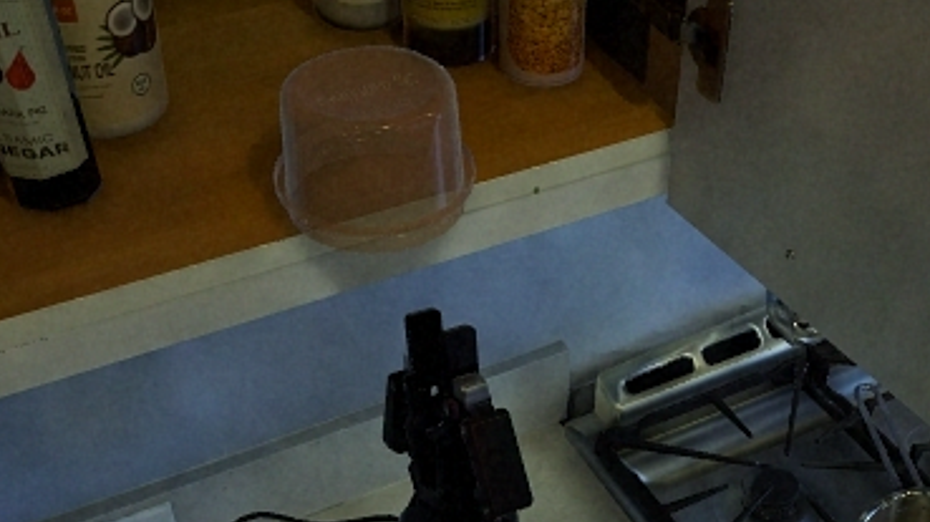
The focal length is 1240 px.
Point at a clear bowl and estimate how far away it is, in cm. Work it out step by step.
Location: (374, 195)
Endpoints: (374, 46), (374, 252)
Size in pixels = 252 - 46 = 206 px
Actual size ≈ 12.0 cm
Depth = focal length * actual size / size in pixels = 1240 * 12.0 / 206 = 72.2 cm
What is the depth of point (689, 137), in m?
0.785
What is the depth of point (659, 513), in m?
1.250
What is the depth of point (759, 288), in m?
1.454
